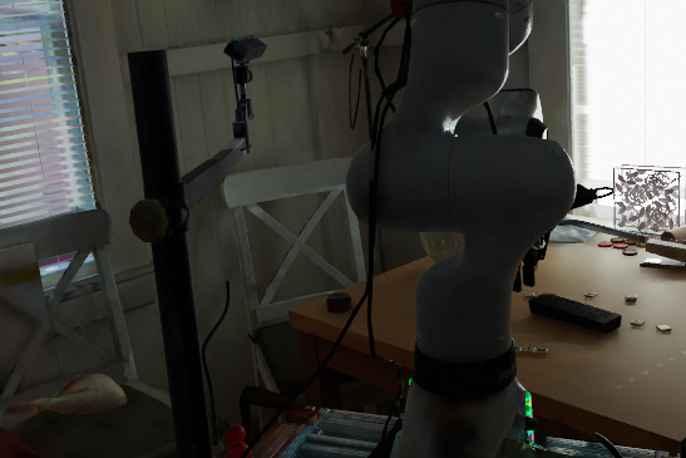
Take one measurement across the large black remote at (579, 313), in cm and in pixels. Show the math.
Actual span ~ 16.5 cm
Edge pixels: (530, 299), (620, 325)
Apparent span = sqrt((620 - 530)**2 + (325 - 299)**2) = 94 px
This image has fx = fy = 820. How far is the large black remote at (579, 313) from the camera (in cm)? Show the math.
Depth = focal length * actual span / apparent span = 820 * 16.5 / 94 = 143.9 cm
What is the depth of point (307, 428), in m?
1.124
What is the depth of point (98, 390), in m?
1.407
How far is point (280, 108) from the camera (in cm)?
246.9
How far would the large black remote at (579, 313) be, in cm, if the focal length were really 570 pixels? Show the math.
Depth = focal length * actual span / apparent span = 570 * 16.5 / 94 = 100.1 cm
